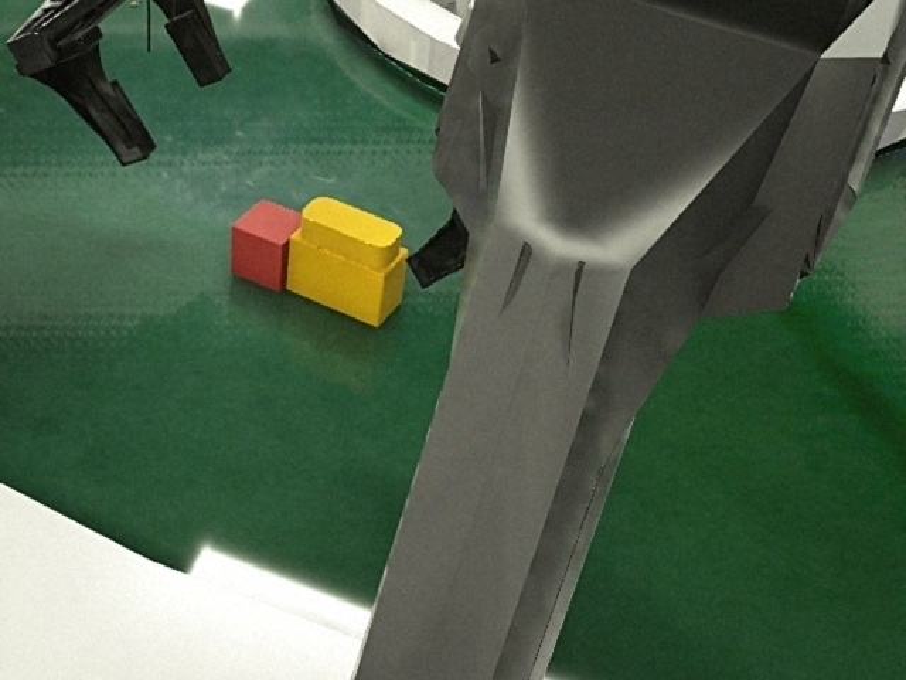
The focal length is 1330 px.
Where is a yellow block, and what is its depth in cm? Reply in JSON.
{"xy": [350, 241], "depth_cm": 76.1}
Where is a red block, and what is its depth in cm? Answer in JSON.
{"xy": [255, 233], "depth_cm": 78.1}
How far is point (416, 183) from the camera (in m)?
0.913
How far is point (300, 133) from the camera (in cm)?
94.1
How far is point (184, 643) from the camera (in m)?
0.549
